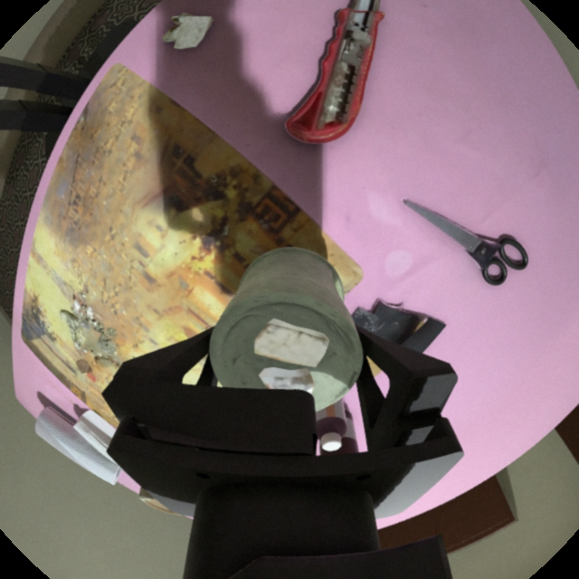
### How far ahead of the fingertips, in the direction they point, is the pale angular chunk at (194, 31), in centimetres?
8.5cm.

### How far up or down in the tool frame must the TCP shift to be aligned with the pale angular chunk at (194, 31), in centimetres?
Up by 22.9cm.

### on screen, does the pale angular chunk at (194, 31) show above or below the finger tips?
Above.

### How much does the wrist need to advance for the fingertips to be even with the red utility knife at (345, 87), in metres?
0.078m.

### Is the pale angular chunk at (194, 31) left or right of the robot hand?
Left.

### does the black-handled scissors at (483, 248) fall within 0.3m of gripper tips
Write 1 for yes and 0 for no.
1

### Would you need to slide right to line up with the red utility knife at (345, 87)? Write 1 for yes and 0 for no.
1

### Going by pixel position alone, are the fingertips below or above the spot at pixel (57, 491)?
Above.

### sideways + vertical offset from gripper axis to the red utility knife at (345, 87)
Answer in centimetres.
Right by 4.4cm, then up by 16.3cm.

